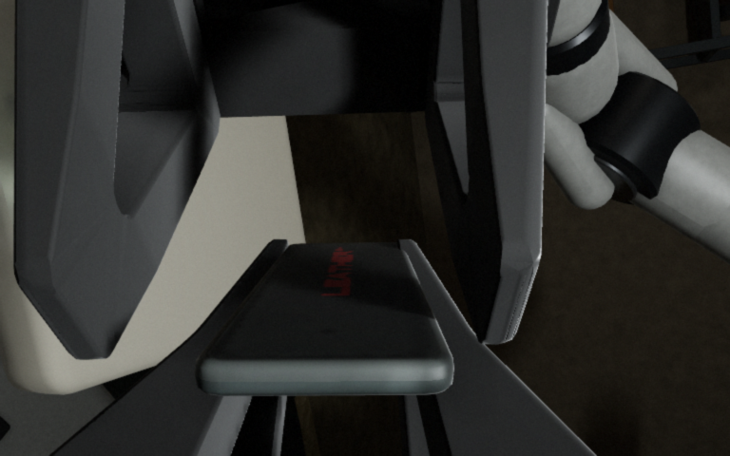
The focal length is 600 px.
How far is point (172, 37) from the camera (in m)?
0.097
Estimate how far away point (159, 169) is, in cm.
7.9
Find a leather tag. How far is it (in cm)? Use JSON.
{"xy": [312, 332], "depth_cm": 5.5}
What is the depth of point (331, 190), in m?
2.045
